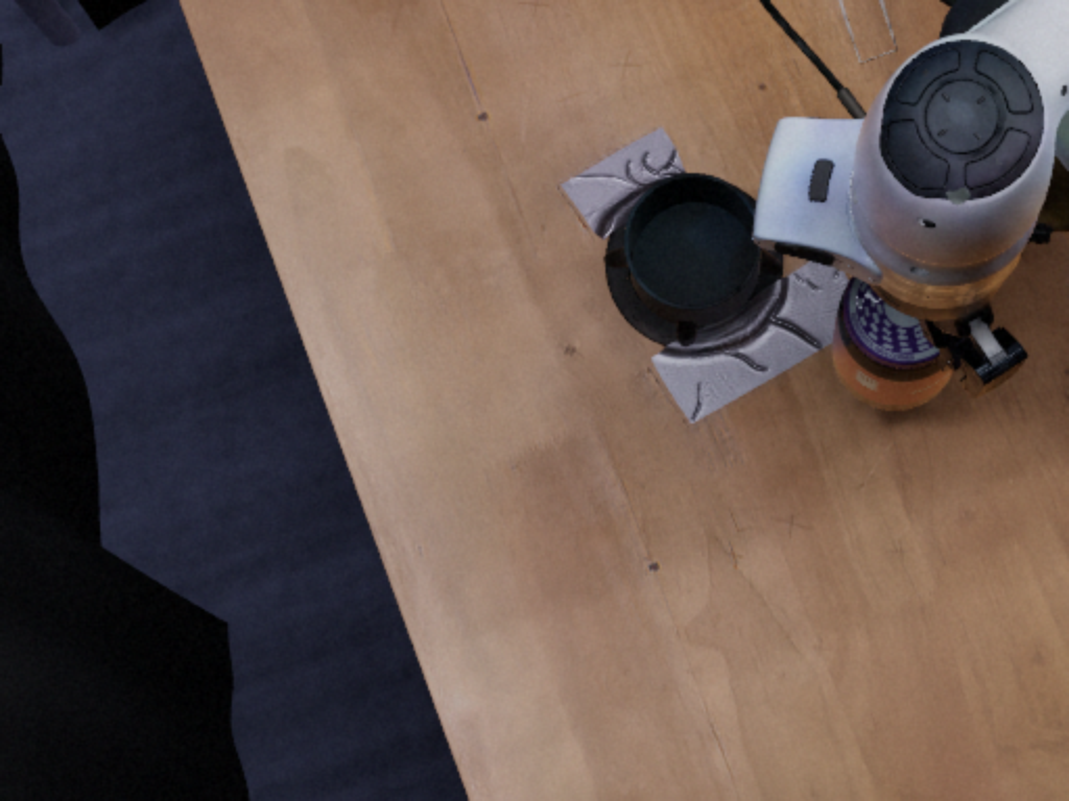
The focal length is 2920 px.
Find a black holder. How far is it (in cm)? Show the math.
Position in the image: (700, 307)
Opposite edges: (641, 139), (779, 373)
Apparent span = √((779 − 641)² + (373 − 139)²) = 272 px
Actual span ≈ 16.5 cm
Distance = focal length × actual span ÷ apparent span = 2920 × 16.5 ÷ 272 = 177.1 cm
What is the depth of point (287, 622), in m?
2.58
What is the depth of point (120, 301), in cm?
264.2
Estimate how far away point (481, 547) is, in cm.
171.9
